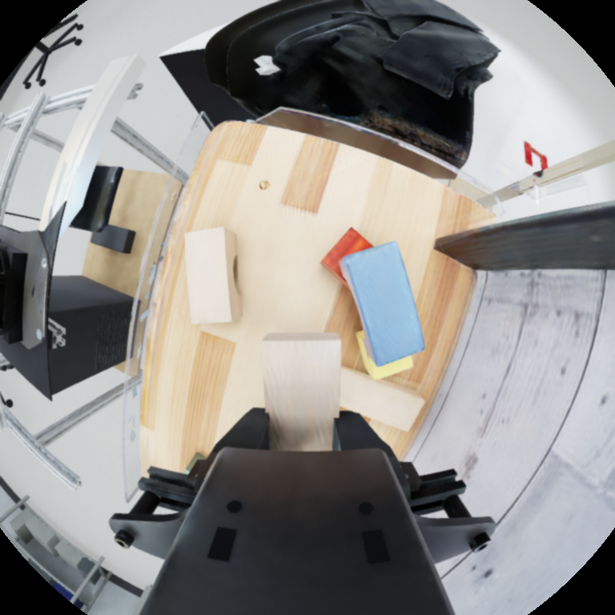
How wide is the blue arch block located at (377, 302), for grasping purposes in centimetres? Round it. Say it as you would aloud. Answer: Three centimetres.
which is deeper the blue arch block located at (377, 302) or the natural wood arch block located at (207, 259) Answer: The natural wood arch block.
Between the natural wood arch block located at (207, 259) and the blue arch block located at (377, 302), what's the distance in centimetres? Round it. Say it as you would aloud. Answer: Eleven centimetres.
